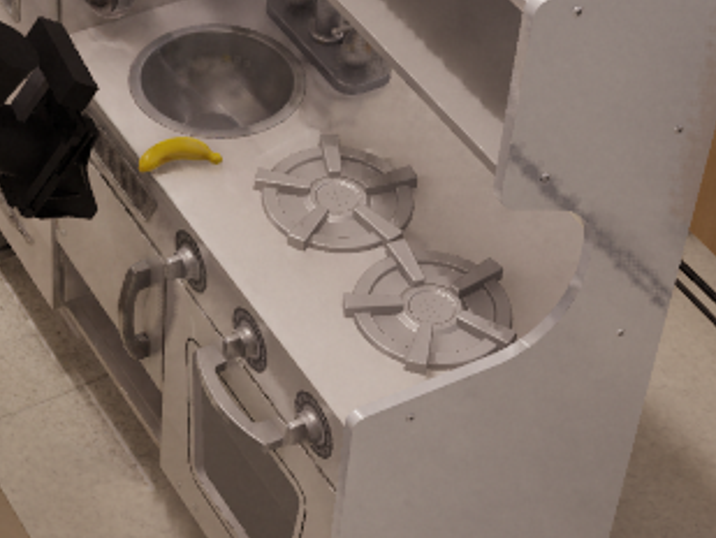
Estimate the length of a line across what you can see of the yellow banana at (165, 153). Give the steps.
Physical span ≈ 6.0 cm
Edge pixels: (141, 156), (210, 149)
Apparent span = √((210 - 141)² + (156 - 149)²) = 69 px
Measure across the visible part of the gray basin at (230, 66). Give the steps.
Physical span ≈ 15.9 cm
Edge pixels: (128, 81), (305, 81)
Apparent span = 305 - 128 = 177 px
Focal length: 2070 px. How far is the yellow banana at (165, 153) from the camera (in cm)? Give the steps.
Distance = focal length × physical span / apparent span = 2070 × 6.0 / 69 = 180.0 cm
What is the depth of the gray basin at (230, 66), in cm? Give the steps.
Distance = focal length × physical span / apparent span = 2070 × 15.9 / 177 = 185.9 cm
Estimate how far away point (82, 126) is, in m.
1.734
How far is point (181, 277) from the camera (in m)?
1.754
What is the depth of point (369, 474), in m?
1.597
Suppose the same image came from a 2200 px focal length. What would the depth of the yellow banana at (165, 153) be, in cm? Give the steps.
Distance = focal length × physical span / apparent span = 2200 × 6.0 / 69 = 191.3 cm
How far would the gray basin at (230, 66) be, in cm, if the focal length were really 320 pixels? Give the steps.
Distance = focal length × physical span / apparent span = 320 × 15.9 / 177 = 28.7 cm
